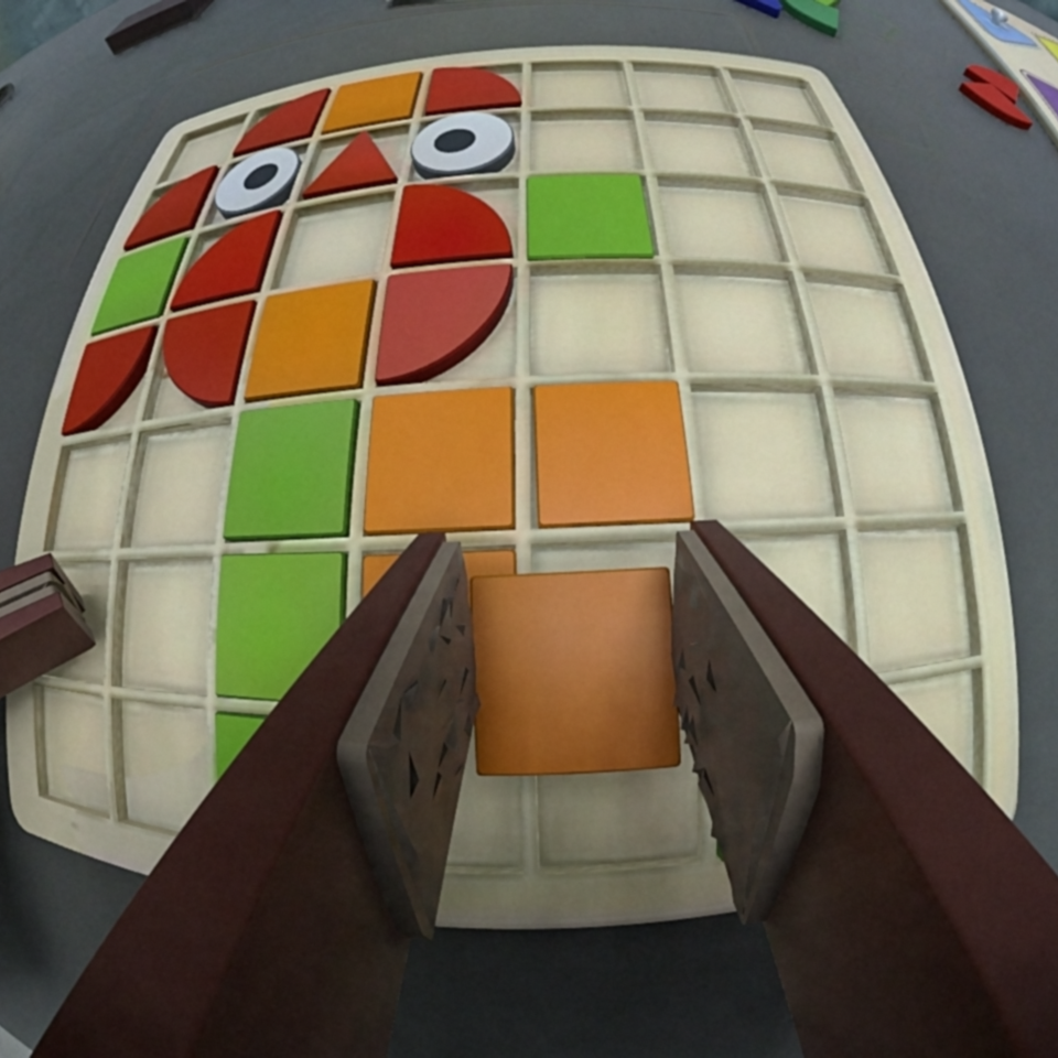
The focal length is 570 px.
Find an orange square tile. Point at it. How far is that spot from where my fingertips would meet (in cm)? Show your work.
Where the fingertips would meet: pixel (571, 617), depth ≈ 7.1 cm
Orange square tile: pixel (603, 657), depth ≈ 7.0 cm
Ahead = object depth - fingertip depth = 7.0 - 7.1 = -0.1 cm
Right of the fingertips ≈ 0.4 cm
Down from the fingertips ≈ 0.5 cm
Distance = sqrt(ahead^2 + right^2 + down^2) = sqrt((-0.1)^2 + 0.4^2 + 0.5^2) = 0.6 cm
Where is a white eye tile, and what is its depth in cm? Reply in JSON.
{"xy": [473, 132], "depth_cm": 11.6}
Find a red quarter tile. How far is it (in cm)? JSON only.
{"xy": [461, 309], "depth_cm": 10.3}
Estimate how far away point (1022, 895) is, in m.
0.015
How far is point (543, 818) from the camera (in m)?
0.085
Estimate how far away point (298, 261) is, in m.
0.113
